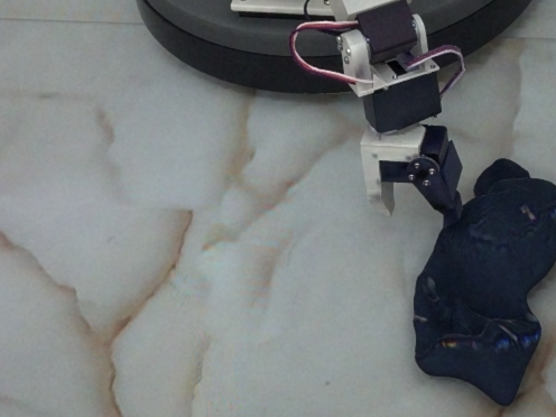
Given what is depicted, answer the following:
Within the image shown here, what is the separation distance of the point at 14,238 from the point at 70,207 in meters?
0.05

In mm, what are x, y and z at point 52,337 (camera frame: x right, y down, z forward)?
(-158, 90, 1011)

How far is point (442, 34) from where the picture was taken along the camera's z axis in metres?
1.10

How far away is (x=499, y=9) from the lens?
3.691 feet

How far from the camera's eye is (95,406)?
3.161 ft

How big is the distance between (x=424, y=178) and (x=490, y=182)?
0.14 metres

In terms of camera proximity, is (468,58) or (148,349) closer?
(148,349)

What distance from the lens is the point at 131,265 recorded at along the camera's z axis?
1.05m

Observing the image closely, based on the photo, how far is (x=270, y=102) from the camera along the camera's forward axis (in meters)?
1.16

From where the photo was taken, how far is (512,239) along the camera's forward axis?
0.97 m

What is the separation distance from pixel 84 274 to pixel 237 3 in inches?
9.23

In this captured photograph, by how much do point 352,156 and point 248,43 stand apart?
0.386ft

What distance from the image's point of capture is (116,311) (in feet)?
3.35

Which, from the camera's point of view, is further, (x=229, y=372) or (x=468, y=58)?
(x=468, y=58)

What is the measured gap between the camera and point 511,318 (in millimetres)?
966

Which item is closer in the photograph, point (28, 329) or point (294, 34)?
point (294, 34)

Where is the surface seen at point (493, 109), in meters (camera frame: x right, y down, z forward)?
(0.166, -0.076, 1.117)

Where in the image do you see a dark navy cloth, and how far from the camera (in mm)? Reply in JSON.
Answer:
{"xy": [517, 243], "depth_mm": 967}
